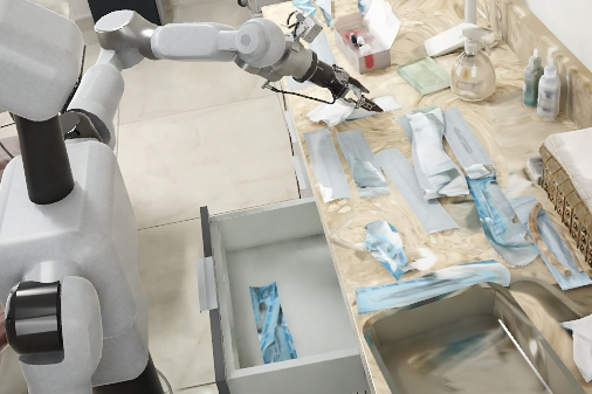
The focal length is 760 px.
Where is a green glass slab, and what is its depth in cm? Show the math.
Location: (422, 68)
Opposite edges: (406, 81), (444, 69)
Apparent size = √((444 − 406)² + (81 − 69)²) = 40 px
True size ≈ 8.6 cm
Distance = focal length × true size / apparent size = 760 × 8.6 / 40 = 163.4 cm
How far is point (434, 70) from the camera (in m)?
1.648
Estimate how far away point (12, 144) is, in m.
2.830
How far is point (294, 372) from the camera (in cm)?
140.7
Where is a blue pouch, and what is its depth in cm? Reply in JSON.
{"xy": [277, 333], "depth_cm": 159.1}
